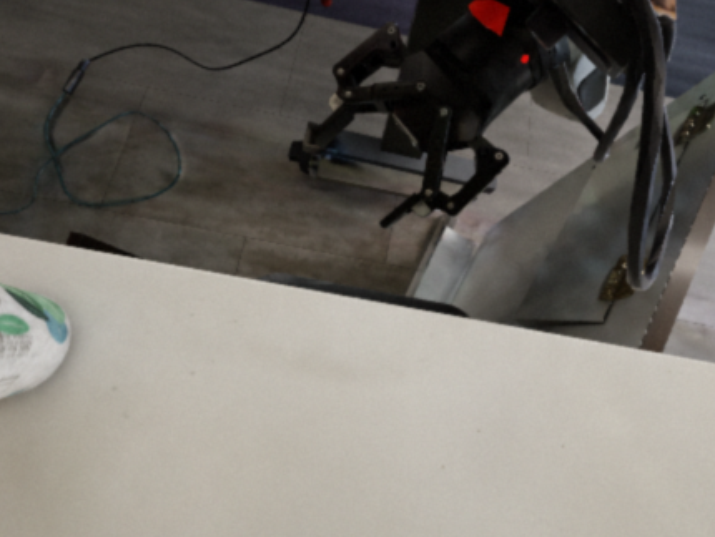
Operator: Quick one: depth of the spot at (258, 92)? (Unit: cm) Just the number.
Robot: 122.2
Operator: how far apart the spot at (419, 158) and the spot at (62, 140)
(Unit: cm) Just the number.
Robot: 116.6
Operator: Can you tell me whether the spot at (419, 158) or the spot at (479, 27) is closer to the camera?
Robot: spot at (479, 27)
